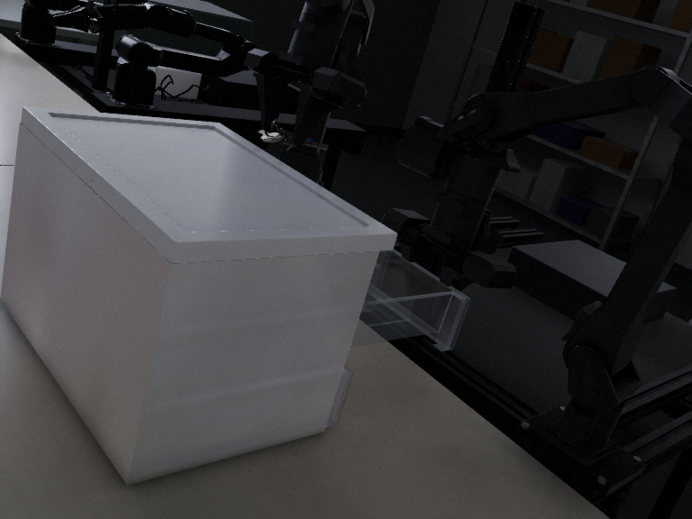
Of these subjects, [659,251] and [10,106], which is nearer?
[659,251]

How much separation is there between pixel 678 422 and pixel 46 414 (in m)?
0.811

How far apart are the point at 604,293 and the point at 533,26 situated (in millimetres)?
545

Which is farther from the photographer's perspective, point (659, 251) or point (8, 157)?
point (8, 157)

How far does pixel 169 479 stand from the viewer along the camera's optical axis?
0.674 m

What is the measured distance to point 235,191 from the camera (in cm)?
73.2

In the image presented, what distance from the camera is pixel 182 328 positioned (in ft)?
2.008

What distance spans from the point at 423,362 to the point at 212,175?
0.477 metres

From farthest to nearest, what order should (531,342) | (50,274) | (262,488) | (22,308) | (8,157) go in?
(8,157) > (531,342) > (22,308) > (50,274) > (262,488)

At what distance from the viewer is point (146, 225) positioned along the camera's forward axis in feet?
1.978

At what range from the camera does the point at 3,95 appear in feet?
5.439

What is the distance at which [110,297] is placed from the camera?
25.91 inches

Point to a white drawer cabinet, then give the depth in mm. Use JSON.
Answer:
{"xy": [133, 286], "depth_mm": 624}

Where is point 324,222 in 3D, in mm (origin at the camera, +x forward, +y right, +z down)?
(719, -20, -36)

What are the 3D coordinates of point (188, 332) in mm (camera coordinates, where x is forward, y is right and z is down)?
(618, -131, 60)

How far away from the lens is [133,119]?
0.864 meters

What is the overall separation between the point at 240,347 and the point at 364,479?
20.1 cm

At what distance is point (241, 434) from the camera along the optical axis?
72.0cm
